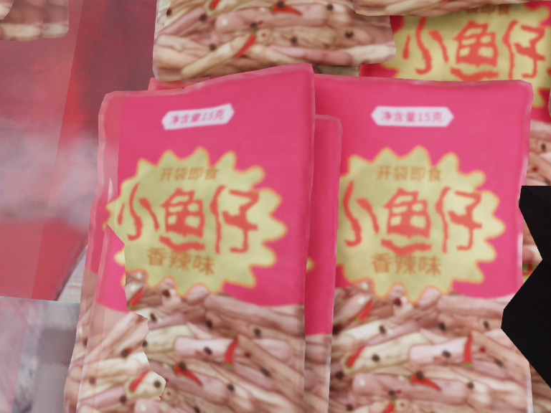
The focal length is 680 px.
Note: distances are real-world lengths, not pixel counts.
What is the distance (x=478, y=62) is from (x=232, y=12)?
83 millimetres

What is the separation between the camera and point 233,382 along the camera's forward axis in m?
0.189

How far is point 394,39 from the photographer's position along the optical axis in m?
0.232

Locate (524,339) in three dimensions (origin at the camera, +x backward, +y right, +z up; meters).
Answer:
(-0.094, 0.033, -0.018)

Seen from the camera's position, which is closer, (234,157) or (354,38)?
(234,157)

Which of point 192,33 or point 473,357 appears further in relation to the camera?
point 192,33

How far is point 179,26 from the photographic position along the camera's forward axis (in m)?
0.236

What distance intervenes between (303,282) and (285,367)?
2.4 cm

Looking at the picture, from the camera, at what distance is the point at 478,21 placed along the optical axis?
229 millimetres

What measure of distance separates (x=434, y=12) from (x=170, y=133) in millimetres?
90

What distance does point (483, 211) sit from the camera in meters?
0.214

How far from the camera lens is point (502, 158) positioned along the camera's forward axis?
0.218 meters

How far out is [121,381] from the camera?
0.693ft

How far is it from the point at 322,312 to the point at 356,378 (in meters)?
0.025

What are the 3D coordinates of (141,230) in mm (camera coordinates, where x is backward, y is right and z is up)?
(-214, -42, -8)

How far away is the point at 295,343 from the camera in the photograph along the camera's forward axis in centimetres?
18.4

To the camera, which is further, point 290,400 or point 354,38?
point 354,38
